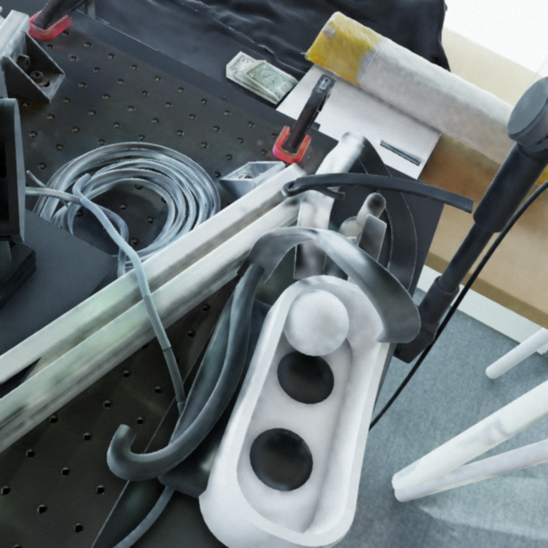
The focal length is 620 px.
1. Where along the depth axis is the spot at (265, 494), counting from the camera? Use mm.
399 millimetres.
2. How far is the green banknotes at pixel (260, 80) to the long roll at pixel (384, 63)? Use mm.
164 millimetres.
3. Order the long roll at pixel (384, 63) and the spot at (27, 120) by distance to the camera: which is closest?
The spot at (27, 120).
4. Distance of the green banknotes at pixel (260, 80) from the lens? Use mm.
801 millimetres.
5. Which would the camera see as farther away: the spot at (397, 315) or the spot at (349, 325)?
The spot at (349, 325).
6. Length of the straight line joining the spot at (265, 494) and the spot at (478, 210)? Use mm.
238 millimetres.
